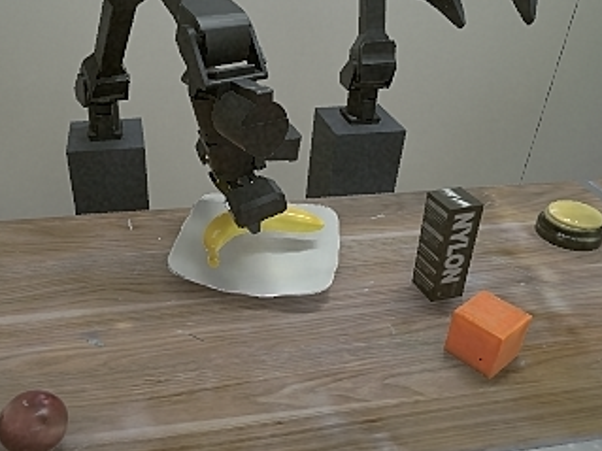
true distance the push button @ (553, 223) to the orange block @ (495, 323) (mm): 289
depth at the black box @ (451, 253) (mm): 672
the push button @ (553, 223) observed depth (mm): 830
distance from camera to the orange block @ (495, 323) (mm): 600
the spot at (134, 204)–the black box @ (451, 253) distance (mm): 626
the spot at (550, 185) z-depth (mm): 985
how much farther the spot at (76, 300) is than the spot at (389, 450) (mm): 120
the spot at (389, 450) ↔ the spot at (584, 268) distance (mm): 413
